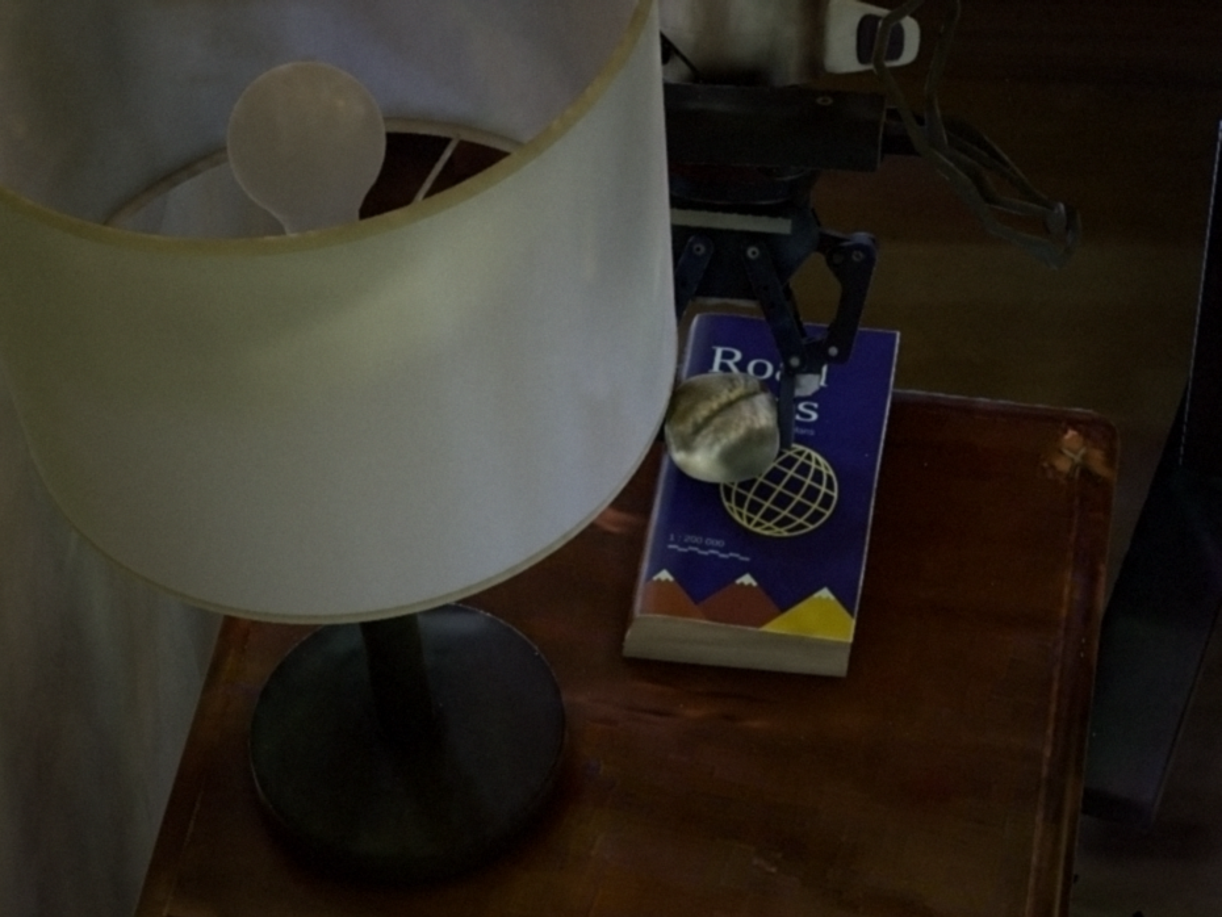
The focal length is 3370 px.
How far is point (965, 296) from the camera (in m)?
2.42
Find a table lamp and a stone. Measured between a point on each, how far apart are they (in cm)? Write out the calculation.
Table lamp: pixel (526, 298), depth ~ 117.8 cm
Stone: pixel (704, 415), depth ~ 159.4 cm
Offset across the image ~ 8.7 cm
Depth offset = 159.4 - 117.8 = 41.6 cm
Total distance = sqrt(offset across the image**2 + depth offset**2) = sqrt(8.7**2 + 41.6**2) = 42.5 cm
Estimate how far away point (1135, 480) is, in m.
2.30
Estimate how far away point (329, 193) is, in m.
1.25
